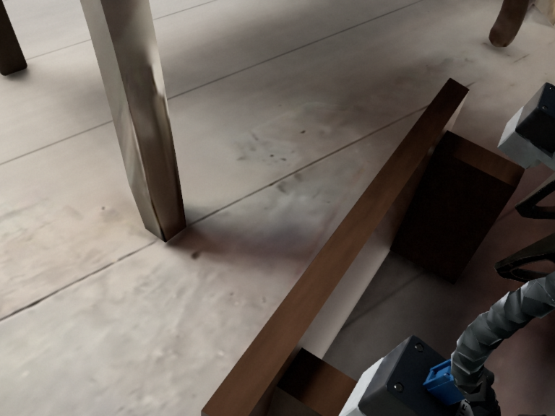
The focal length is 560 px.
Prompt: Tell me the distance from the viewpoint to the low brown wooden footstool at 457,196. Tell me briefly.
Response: The low brown wooden footstool at 457,196 sits about 16.6 in away.

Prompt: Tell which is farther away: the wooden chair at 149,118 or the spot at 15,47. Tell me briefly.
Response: I think the spot at 15,47.

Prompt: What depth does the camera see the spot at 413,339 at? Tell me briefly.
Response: 8.8 in, roughly.

